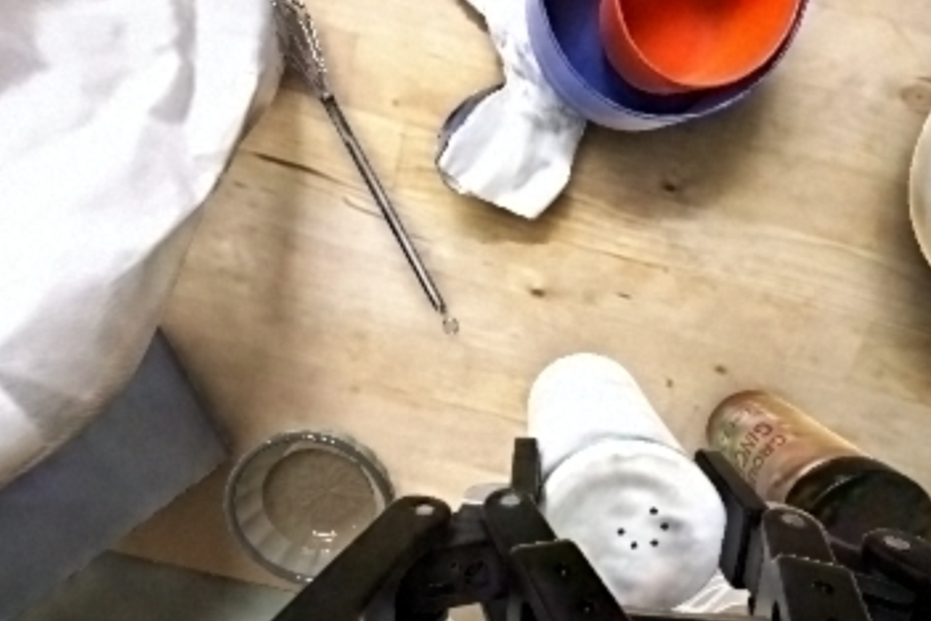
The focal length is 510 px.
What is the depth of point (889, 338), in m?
0.27
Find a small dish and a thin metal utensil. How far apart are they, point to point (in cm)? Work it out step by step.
Small dish: at (301, 516), depth ≈ 28.7 cm
Thin metal utensil: at (431, 293), depth ≈ 26.2 cm
Offset across the image ≈ 14.4 cm
Depth offset = 28.7 − 26.2 = 2.5 cm
Distance = √(offset across the image² + depth offset²) = √(14.4² + 2.5²) = 14.6 cm
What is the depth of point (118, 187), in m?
0.18
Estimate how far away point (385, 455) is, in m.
0.29
